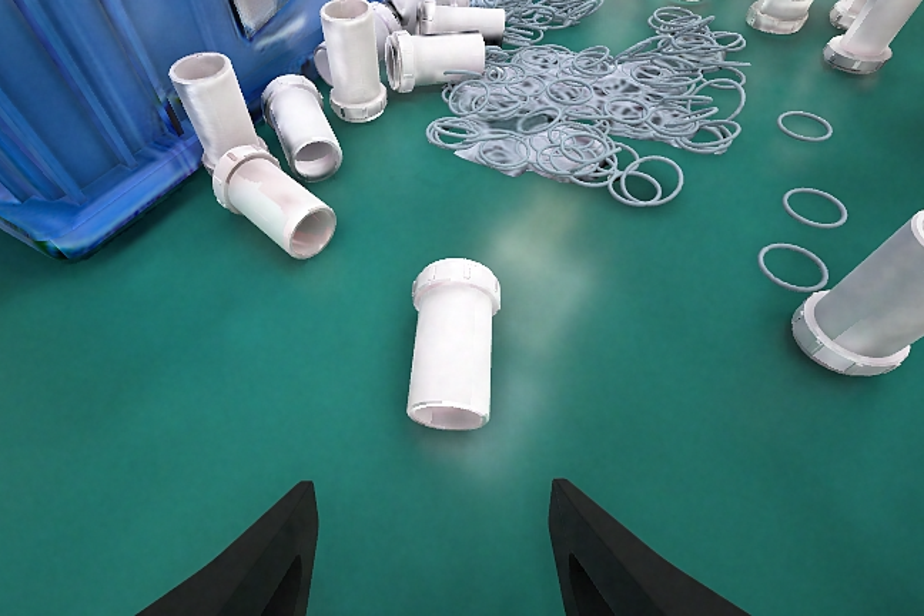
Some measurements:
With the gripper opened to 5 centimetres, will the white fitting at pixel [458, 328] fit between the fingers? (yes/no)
Yes.
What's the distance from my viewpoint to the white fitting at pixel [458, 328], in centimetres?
14.1 centimetres.
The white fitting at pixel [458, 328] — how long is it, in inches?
2.2 inches.
